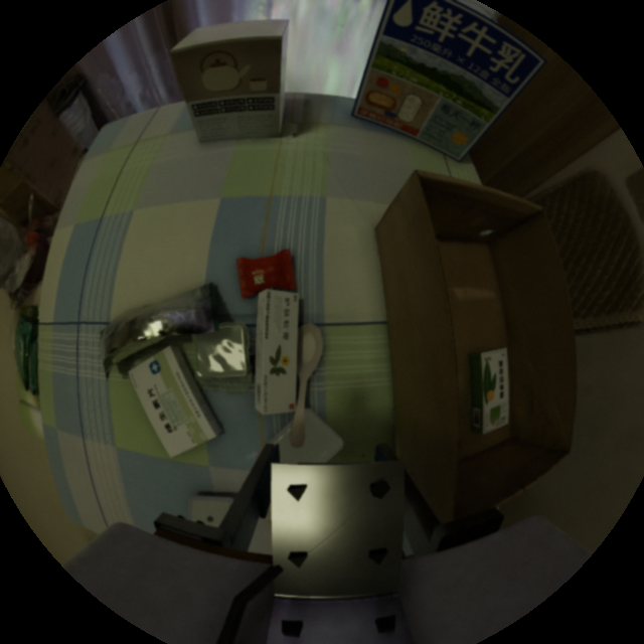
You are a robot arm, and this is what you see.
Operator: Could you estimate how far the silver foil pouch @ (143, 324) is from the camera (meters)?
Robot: 0.198 meters
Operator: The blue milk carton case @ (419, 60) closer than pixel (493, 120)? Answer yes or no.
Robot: yes
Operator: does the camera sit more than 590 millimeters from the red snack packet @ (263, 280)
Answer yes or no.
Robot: no
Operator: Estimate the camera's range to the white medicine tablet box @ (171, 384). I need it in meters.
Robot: 0.230 meters
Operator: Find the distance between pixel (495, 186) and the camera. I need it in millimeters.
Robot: 588 millimeters
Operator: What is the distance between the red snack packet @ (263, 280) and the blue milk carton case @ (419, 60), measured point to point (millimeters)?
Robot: 399 millimeters
